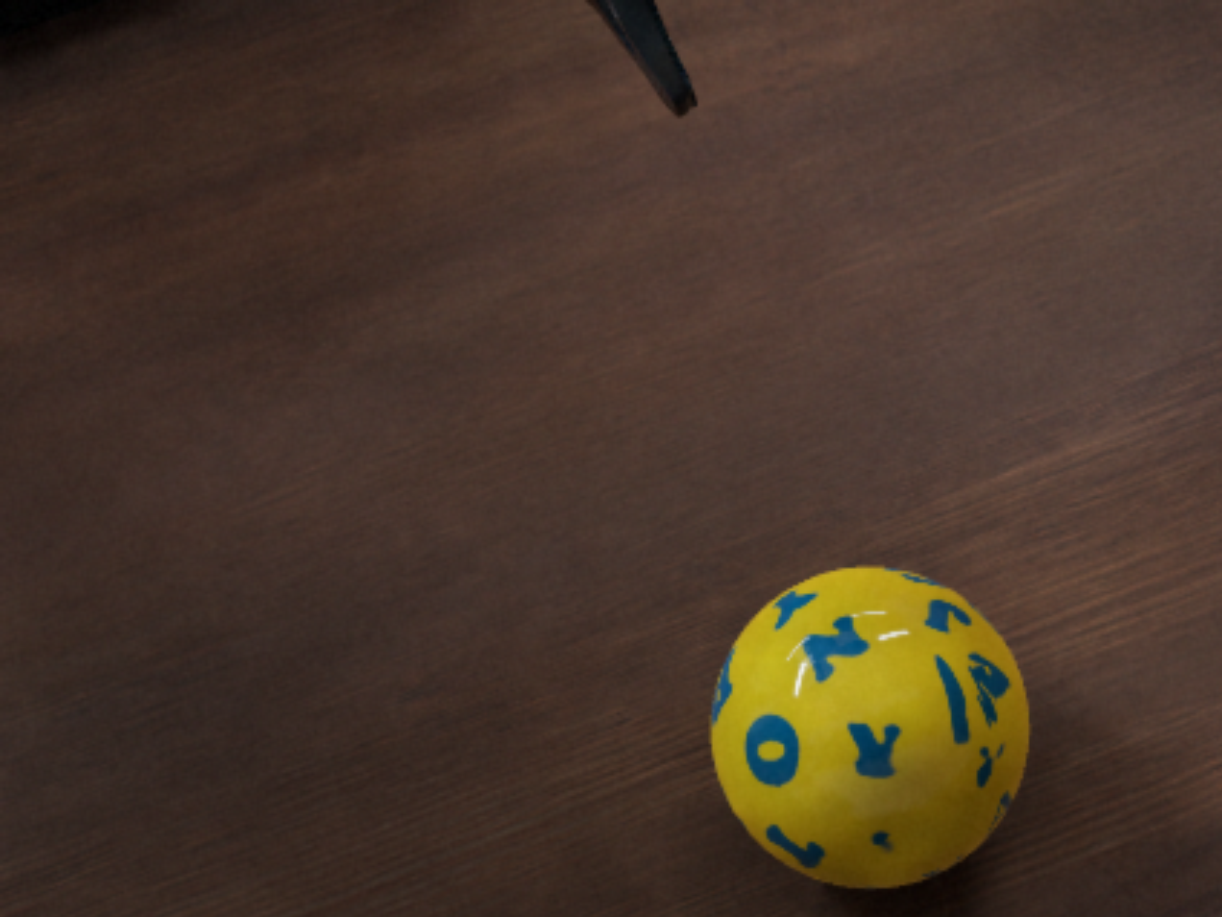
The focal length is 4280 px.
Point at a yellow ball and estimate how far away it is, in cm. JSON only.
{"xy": [880, 664], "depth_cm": 84.9}
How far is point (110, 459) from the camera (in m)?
0.955
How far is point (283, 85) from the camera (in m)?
1.007
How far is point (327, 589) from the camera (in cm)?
93.6
